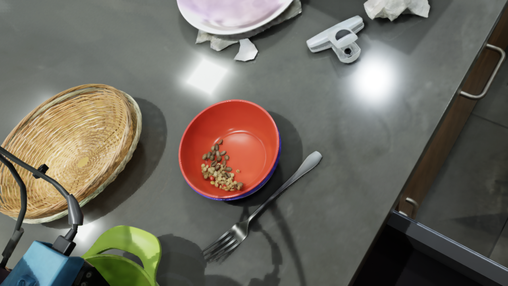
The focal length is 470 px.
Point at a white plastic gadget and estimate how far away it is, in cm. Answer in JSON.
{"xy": [342, 43], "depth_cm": 64.8}
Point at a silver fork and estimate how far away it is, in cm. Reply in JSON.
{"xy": [312, 159], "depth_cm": 63.3}
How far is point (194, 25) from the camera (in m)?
0.73
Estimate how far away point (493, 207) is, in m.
1.42
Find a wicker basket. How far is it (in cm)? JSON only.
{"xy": [82, 172], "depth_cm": 70.0}
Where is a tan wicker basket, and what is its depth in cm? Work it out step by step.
Pixel: (62, 121)
Endpoints: (62, 103), (78, 134)
Size in pixels = sqrt((78 - 62)^2 + (134 - 103)^2) = 35 px
Actual size ≈ 5.5 cm
Depth = focal length * actual size / size in pixels = 470 * 5.5 / 35 = 73.9 cm
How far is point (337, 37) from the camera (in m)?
0.66
